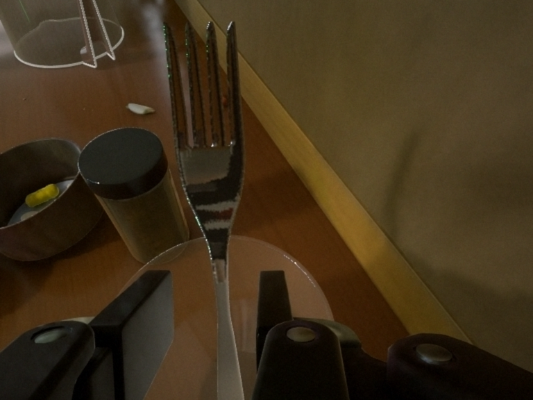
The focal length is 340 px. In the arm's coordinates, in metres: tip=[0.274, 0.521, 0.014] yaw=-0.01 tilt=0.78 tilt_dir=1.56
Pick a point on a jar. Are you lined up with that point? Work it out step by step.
Jar: pixel (163, 216)
Spot straight below the gripper: (228, 340)
Gap right in the image ≈ -0.047 m
Gap up in the image ≈ 0.080 m
Image right, in the arm's axes = (cos(yaw), sin(yaw)) = (cos(-0.01), sin(-0.01)) = (1.000, -0.010)
Image up, in the arm's axes = (-sin(yaw), cos(yaw)) = (0.010, 1.000)
Move = gap right * image right + gap up * image up = -0.047 * (1.000, -0.010) + 0.080 * (0.010, 1.000) = (-0.046, 0.080) m
New position = tip + move = (0.274, 0.521) + (-0.046, 0.080) = (0.228, 0.601) m
Length of the move = sqrt((-0.046)^2 + 0.080^2) = 0.092 m
Lined up (within 0.02 m)? 0.092 >= 0.02, so no
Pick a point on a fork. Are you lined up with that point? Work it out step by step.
Fork: pixel (206, 171)
Spot straight below the gripper: (228, 340)
Gap right in the image ≈ -0.005 m
Gap up in the image ≈ 0.039 m
Image right, in the arm's axes = (cos(yaw), sin(yaw)) = (cos(-0.01), sin(-0.01)) = (1.000, -0.010)
Image up, in the arm's axes = (-sin(yaw), cos(yaw)) = (0.010, 1.000)
Move = gap right * image right + gap up * image up = -0.005 * (1.000, -0.010) + 0.039 * (0.010, 1.000) = (-0.005, 0.039) m
New position = tip + move = (0.274, 0.521) + (-0.005, 0.039) = (0.269, 0.560) m
Length of the move = sqrt((-0.005)^2 + 0.039^2) = 0.039 m
Lined up (within 0.02 m)? 0.039 >= 0.02, so no
